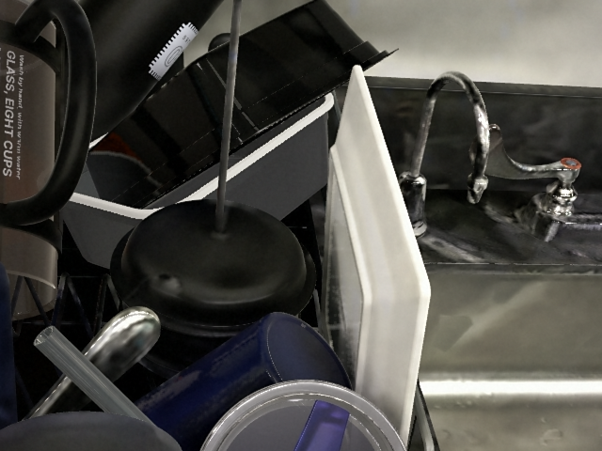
### At what distance from the camera does the white rectangular plate at (379, 265) appear? Use cm. Digits only.
38.0

### Of the faucet lever at (515, 169) and the metal utensil at (130, 336), which has the smaller depth?
metal utensil

### Checking: how far is the faucet lever at (515, 169) from the white rectangular plate at (379, 265)? Use cm. Digits only.
42.2

### Need to know the nearer one: pixel (473, 278) or the translucent straw at (93, 377).
translucent straw at (93, 377)

### From the camera's point of view, is pixel (415, 330) or pixel (355, 150) farther away?
pixel (355, 150)

### closest to cam between pixel (547, 342) and pixel (112, 102)?
pixel (112, 102)

